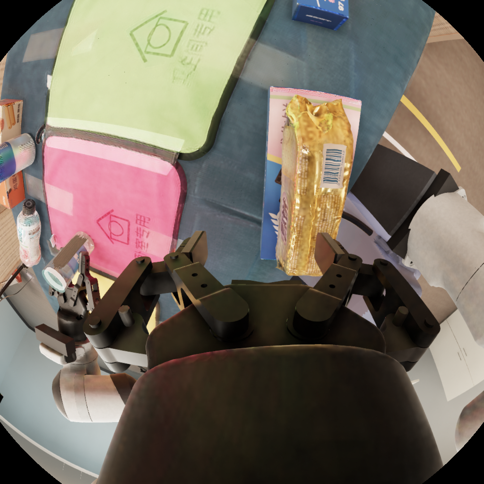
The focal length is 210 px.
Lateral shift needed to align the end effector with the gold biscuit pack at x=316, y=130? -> Right: 43mm
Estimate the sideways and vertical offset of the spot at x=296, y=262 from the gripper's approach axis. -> Right: 39mm; down: 42mm
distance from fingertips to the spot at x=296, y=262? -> 73mm
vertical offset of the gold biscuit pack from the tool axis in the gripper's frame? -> Up: 85mm
